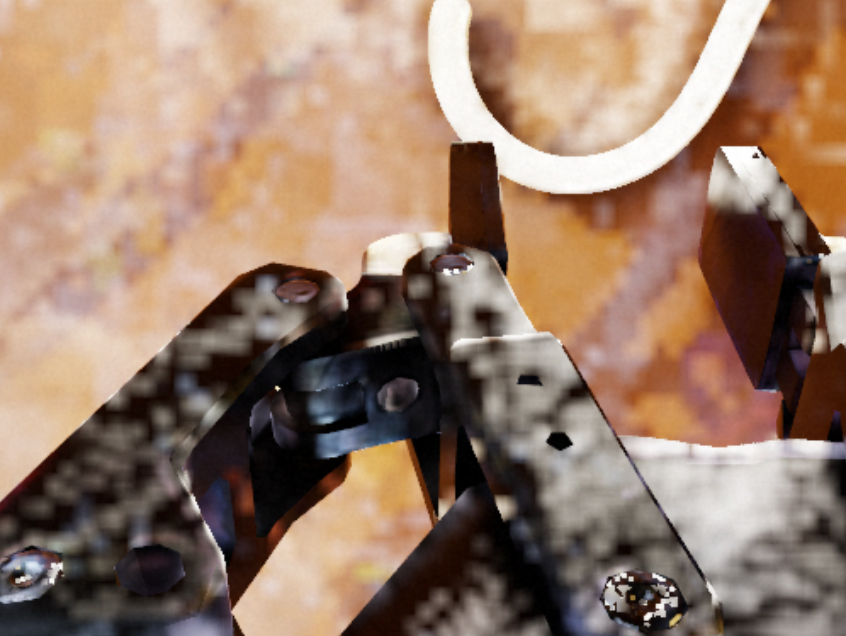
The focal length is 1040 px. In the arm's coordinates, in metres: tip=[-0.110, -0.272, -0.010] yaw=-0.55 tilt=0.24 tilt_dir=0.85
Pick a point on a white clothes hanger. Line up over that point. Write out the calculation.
White clothes hanger: pixel (445, 63)
Spot straight below the gripper: (552, 150)
Error right in the image ≈ -0.023 m
Error up in the image ≈ 0.018 m
Image right, in the arm's axes = (cos(yaw), sin(yaw)) = (cos(-0.55), sin(-0.55)) = (0.853, -0.523)
Image up, in the arm's axes = (-sin(yaw), cos(yaw)) = (0.523, 0.853)
Move = error right · image right + error up · image up = -0.023 · (0.853, -0.523) + 0.018 · (0.523, 0.853) = (-0.010, 0.027) m
Goal = tip + move = (-0.110, -0.272) + (-0.010, 0.027) = (-0.120, -0.245) m
Length of the move = √((-0.010)² + 0.027²) = 0.029 m
Lined up before moving (within 0.02 m)? 0.029 ≥ 0.02, so no
